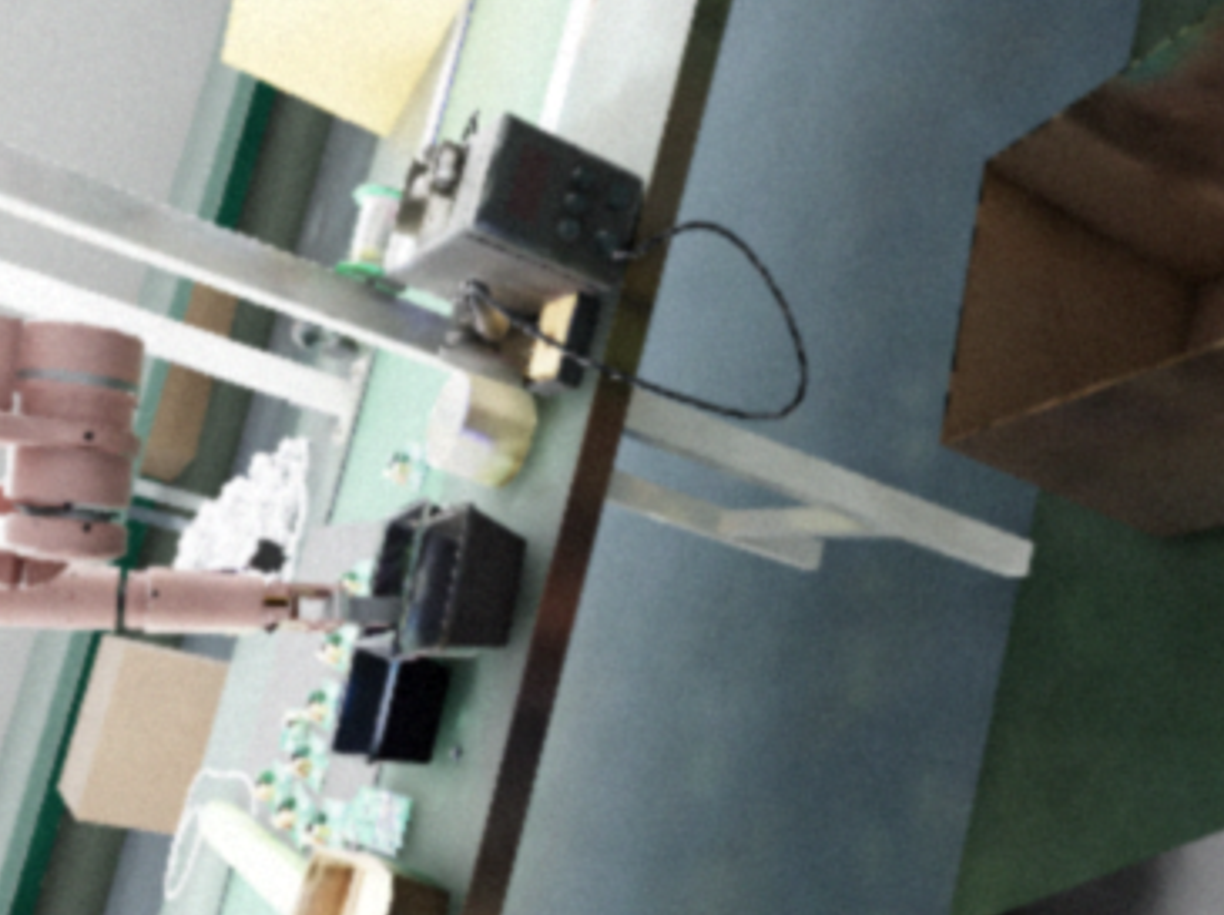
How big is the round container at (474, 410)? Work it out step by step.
Actual size ~ 8.1 cm
Edge pixels: (464, 478), (496, 382)
Size in pixels = sqrt((496 - 464)**2 + (478 - 382)**2) = 101 px
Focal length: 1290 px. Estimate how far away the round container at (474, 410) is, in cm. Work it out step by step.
Distance from the camera = focal length * actual size / size in pixels = 1290 * 8.1 / 101 = 103.5 cm
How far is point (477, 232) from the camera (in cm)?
91.9
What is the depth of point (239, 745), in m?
1.556
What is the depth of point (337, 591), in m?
1.002
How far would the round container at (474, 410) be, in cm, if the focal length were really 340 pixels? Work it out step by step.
Distance from the camera = focal length * actual size / size in pixels = 340 * 8.1 / 101 = 27.3 cm
